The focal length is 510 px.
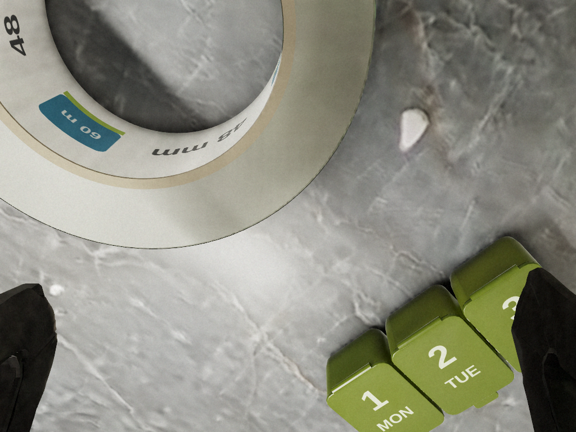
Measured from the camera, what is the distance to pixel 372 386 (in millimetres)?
186

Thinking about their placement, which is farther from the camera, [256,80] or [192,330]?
[192,330]

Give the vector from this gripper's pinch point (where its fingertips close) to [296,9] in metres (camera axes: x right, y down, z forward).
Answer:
(0.004, -0.067, 0.014)

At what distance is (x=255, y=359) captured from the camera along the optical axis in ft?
0.70

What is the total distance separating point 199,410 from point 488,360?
0.12 metres

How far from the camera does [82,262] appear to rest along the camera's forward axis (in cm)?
19.4

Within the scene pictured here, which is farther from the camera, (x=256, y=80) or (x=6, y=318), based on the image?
(x=256, y=80)

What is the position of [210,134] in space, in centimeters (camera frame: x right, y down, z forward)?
(-2.4, -2.6, 16.1)

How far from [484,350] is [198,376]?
0.12 m

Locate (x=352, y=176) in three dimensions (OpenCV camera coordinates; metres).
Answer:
(0.022, -0.014, 0.177)

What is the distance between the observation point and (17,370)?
0.302 feet

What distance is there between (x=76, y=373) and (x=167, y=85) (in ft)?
0.43

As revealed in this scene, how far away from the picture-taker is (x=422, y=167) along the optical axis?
0.17 m

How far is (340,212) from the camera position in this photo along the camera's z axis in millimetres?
183

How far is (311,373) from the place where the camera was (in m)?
0.21

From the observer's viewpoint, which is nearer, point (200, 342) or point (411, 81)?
point (411, 81)

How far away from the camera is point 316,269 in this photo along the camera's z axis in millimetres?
193

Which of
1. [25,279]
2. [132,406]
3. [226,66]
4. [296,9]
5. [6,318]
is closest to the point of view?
[6,318]

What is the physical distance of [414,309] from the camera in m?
0.19

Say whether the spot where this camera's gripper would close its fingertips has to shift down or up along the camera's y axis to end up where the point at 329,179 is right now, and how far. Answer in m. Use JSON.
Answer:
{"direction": "up", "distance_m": 0.033}

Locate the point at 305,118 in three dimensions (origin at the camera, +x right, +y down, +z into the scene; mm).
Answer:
(4, -24, 125)

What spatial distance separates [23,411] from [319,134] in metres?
0.09

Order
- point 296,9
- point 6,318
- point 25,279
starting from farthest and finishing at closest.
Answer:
point 25,279
point 296,9
point 6,318

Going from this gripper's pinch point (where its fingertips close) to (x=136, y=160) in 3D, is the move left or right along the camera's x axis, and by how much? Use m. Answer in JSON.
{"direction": "left", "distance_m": 0.041}

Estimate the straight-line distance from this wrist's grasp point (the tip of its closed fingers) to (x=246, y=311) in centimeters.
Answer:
10.3

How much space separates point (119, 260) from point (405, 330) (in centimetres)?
10.9

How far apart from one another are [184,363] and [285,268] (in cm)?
6.3
